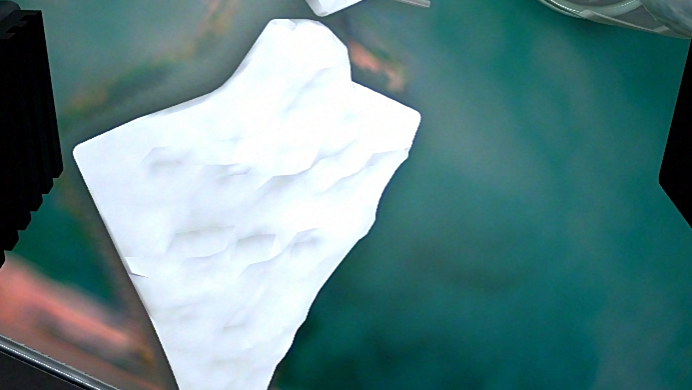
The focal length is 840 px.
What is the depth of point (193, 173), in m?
0.221
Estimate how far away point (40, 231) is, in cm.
22.4
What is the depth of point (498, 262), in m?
0.286
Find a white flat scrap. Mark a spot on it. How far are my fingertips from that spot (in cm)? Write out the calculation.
Where the fingertips would meet: pixel (360, 64), depth ≈ 11.1 cm
White flat scrap: pixel (211, 268), depth ≈ 23.4 cm
Forward = object depth − fingertip depth = 23.4 − 11.1 = 12.3 cm
Right of the fingertips ≈ -3.4 cm
Down from the fingertips ≈ 3.7 cm
Distance = √(forward² + right² + down²) = √(12.3² + (-3.4)² + 3.7²) = 13.3 cm
